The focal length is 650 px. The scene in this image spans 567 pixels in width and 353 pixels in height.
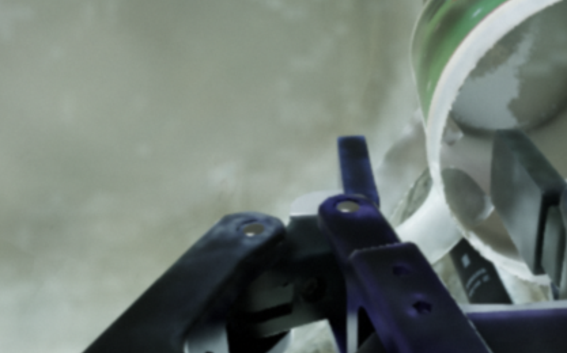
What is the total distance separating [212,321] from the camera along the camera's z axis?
0.341 ft

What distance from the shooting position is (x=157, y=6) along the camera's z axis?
1.334 feet

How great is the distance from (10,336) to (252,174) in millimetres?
167

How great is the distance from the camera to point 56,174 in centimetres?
42.3

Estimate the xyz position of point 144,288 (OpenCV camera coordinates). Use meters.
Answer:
(-0.085, 0.068, 0.410)

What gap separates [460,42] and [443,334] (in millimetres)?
117

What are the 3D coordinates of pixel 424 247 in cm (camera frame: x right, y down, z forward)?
(4.4, 2.2, 20.0)

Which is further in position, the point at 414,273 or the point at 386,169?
the point at 386,169

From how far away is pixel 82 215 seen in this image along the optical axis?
1.391ft

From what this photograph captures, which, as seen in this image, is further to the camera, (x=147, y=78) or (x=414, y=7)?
(x=147, y=78)

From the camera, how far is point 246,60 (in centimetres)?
41.7

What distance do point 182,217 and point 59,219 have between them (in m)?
0.076

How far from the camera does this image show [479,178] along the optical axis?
23.9cm

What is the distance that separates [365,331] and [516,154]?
0.068m

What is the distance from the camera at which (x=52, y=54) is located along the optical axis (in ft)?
1.349

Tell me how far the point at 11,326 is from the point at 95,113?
0.135 meters

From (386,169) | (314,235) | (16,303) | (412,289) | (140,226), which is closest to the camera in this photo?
(412,289)

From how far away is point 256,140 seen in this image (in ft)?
1.398

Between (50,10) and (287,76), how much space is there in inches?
5.87

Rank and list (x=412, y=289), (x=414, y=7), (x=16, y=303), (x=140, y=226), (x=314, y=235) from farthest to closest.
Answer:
(x=140, y=226) → (x=16, y=303) → (x=414, y=7) → (x=314, y=235) → (x=412, y=289)

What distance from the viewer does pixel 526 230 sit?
5.66 inches

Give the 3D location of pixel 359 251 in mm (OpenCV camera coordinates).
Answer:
(12, 12, 104)
